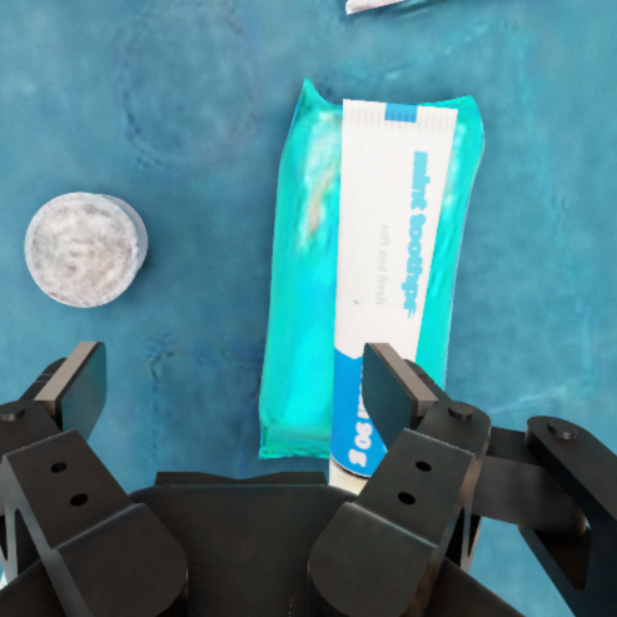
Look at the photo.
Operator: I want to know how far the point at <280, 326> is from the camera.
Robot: about 23.5 cm
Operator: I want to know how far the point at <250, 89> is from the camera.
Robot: about 22.5 cm
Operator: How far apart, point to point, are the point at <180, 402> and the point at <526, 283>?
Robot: about 21.7 cm
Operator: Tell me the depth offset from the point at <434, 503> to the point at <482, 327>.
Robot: about 21.3 cm
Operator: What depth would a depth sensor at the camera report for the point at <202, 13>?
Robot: about 20.7 cm
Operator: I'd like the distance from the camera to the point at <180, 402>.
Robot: about 27.8 cm
